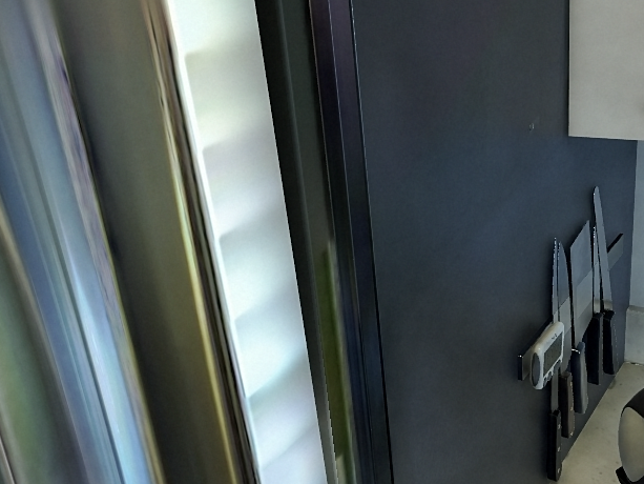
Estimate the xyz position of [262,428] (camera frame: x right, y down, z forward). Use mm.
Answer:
(-45, 140, 549)

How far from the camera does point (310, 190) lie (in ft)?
1.80

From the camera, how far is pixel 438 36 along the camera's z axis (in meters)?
0.61

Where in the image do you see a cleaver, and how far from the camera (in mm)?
(583, 267), 996 mm

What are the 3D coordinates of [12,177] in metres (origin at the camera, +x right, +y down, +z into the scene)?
(-0.239, -0.050, 0.567)

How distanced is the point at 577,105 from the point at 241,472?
0.59 metres

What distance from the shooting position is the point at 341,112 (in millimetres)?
523

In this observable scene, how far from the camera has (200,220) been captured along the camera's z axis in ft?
1.56

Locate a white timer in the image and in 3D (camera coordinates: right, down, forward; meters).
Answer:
(548, 363), at (0.276, 0.148, 0.878)

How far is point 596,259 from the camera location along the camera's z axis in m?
1.04

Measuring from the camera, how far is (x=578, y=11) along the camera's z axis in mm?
821

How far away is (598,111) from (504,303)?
0.849ft

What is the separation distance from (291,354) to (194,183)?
0.17 m

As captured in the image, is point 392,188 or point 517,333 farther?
point 517,333

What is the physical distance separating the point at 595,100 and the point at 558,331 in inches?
11.13

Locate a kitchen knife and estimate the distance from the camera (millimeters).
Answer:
(555, 449), 993 millimeters

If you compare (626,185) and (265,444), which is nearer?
(265,444)

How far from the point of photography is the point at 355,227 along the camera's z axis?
1.834 feet

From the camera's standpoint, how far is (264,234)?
1.704 ft
